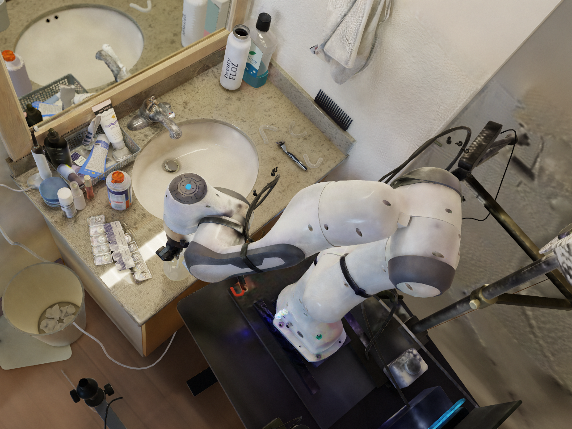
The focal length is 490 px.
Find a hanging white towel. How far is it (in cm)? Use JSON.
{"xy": [349, 49], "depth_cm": 129.4}
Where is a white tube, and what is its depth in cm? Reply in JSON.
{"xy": [106, 119], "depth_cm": 143.2}
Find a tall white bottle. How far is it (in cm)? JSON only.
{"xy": [235, 51], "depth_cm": 152.8}
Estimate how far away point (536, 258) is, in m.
1.227
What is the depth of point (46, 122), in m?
1.330
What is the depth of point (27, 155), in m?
1.351
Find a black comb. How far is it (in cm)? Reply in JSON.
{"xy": [327, 111], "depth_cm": 165.8}
